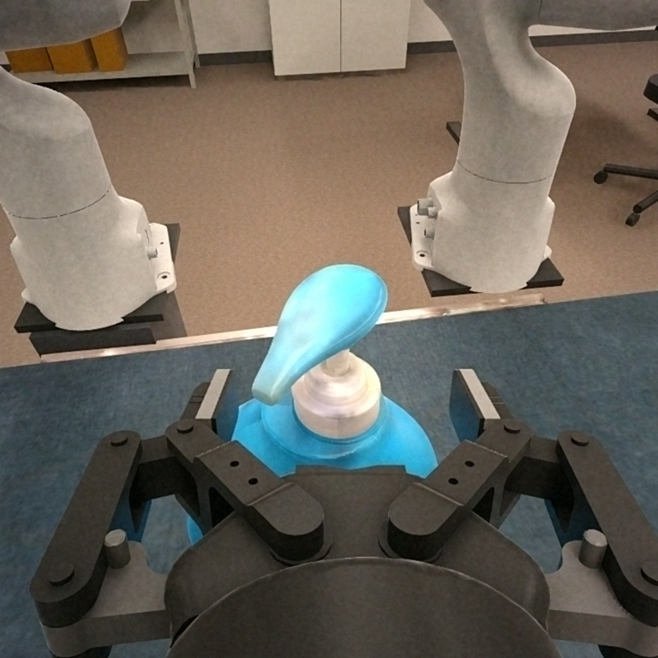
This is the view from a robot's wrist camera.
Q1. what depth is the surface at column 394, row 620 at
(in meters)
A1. 0.069

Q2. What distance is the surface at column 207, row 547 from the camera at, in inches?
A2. 4.5

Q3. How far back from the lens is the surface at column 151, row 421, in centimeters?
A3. 49.6

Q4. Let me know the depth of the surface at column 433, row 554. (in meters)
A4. 0.110

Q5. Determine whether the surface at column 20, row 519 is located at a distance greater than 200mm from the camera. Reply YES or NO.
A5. YES.

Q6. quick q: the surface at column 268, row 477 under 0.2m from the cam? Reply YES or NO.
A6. YES.

